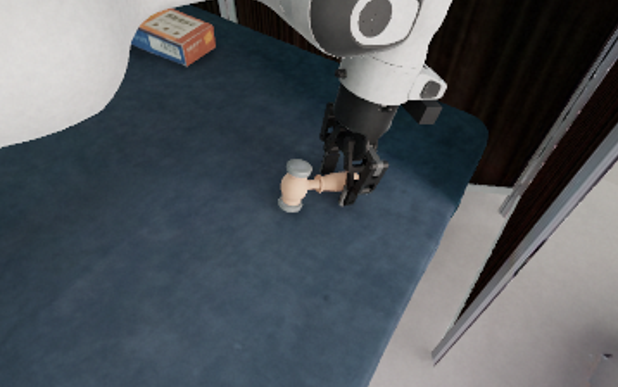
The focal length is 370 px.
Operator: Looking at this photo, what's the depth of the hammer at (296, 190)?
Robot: Depth: 47.9 cm.
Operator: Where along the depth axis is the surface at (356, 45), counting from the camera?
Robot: I'd estimate 29.3 cm.
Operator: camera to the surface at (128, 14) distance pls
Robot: Around 26.9 cm.
